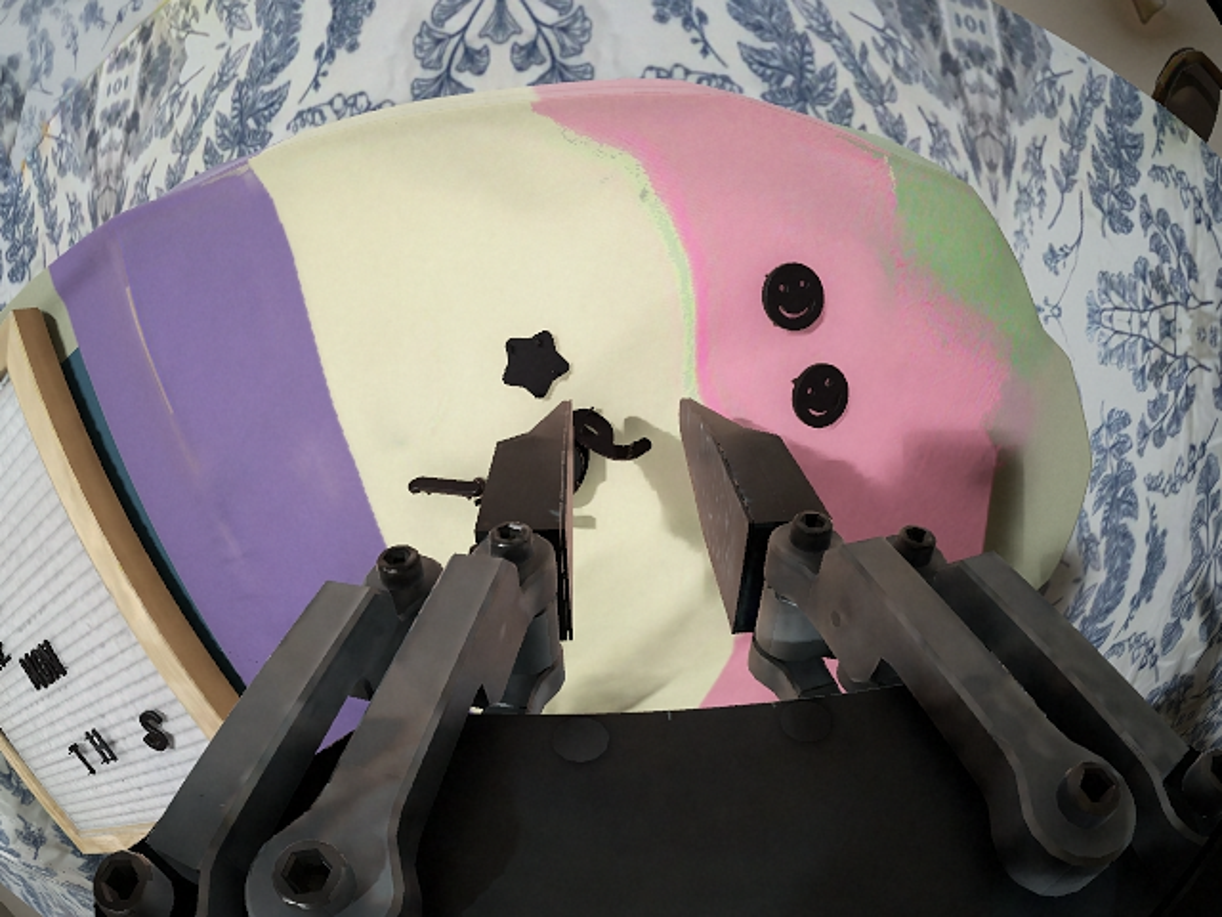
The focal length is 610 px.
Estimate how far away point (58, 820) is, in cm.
20.4
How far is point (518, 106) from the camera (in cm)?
13.7
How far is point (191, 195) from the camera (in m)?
0.139
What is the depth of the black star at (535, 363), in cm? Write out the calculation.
Physical size ≈ 1.6 cm
Endpoints: (535, 334), (535, 399)
Size in the image = 399 - 334 = 65 px
Depth = focal length * physical size / size in the image = 610 * 1.6 / 65 = 15.0 cm
